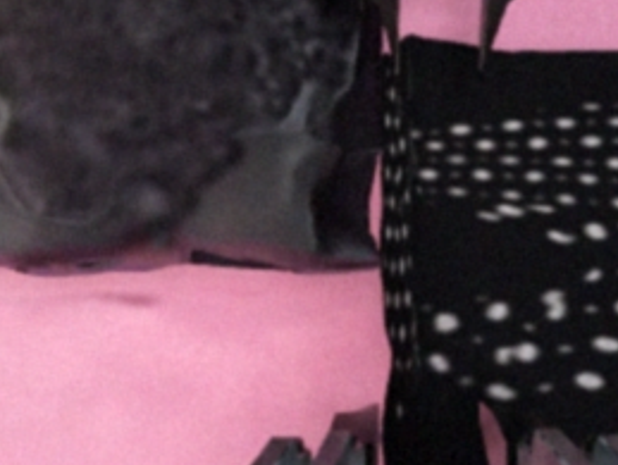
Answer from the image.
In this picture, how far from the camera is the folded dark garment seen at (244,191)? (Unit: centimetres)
27.7 centimetres from the camera.
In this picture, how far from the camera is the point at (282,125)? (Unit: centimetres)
30.1 centimetres from the camera.
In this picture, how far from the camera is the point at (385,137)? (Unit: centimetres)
31.1 centimetres from the camera.
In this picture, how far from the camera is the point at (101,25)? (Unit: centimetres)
29.6 centimetres from the camera.
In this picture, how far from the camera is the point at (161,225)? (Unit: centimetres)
27.0 centimetres from the camera.
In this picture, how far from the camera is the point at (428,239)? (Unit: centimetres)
29.0 centimetres from the camera.
